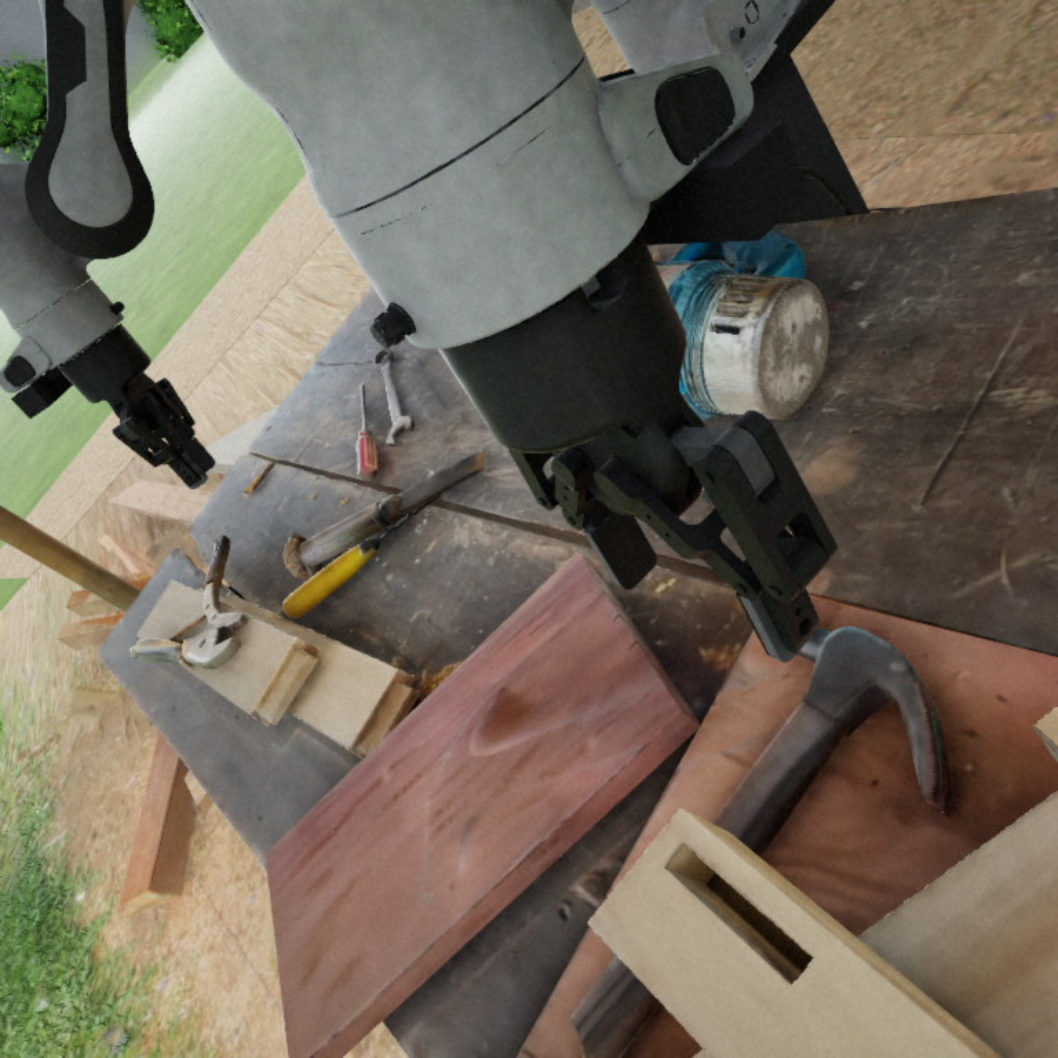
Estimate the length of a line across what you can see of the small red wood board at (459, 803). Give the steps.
Physical size ≈ 34.5 cm
Edges: (278, 972), (641, 636)
Size in pixels = sqrt((641 - 278)^2 + (972 - 636)^2) = 495 px
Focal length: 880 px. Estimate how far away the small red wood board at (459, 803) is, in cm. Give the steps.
Distance = focal length * physical size / size in pixels = 880 * 34.5 / 495 = 61.3 cm
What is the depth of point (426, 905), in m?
0.557
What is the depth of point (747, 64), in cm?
98.0
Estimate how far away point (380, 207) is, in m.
0.233
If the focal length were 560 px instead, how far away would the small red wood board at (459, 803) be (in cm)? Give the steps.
Distance = focal length * physical size / size in pixels = 560 * 34.5 / 495 = 39.0 cm
